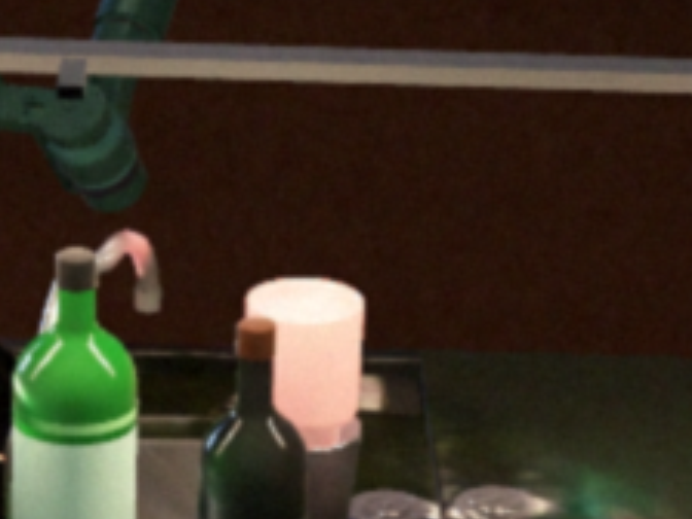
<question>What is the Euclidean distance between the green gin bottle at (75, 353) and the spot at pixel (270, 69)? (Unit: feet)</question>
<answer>Roughly 1 foot.</answer>
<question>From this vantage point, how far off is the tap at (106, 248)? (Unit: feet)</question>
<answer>Roughly 15 feet.</answer>
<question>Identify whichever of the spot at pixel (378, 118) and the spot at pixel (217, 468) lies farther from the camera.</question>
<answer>The spot at pixel (378, 118).</answer>
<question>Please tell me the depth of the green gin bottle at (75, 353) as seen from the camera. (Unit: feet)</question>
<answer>Roughly 14 feet.</answer>
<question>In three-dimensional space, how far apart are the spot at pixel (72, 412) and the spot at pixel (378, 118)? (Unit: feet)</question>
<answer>Roughly 6 feet.</answer>
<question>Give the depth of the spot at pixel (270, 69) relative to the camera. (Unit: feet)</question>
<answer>Roughly 14 feet.</answer>
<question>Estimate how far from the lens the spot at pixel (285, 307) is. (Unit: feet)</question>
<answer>Roughly 15 feet.</answer>
